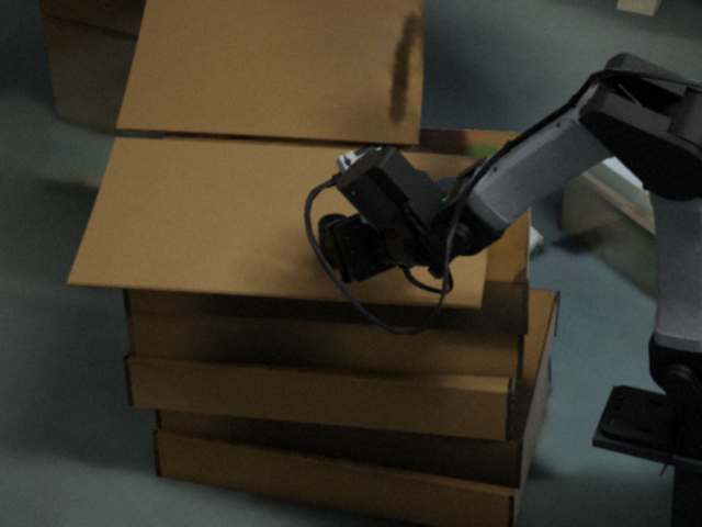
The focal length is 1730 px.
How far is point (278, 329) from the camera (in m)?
2.054
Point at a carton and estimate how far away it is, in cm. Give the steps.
Pixel: (464, 411)
Endpoints: (126, 381), (512, 409)
Span in the image = √((512 - 126)² + (409 - 381)²) = 387 px
Physical span ≈ 47.2 cm
Distance from the camera = focal length · physical span / span in the image = 1730 · 47.2 / 387 = 211.0 cm
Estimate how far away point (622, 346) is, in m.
2.477
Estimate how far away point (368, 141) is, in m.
2.159
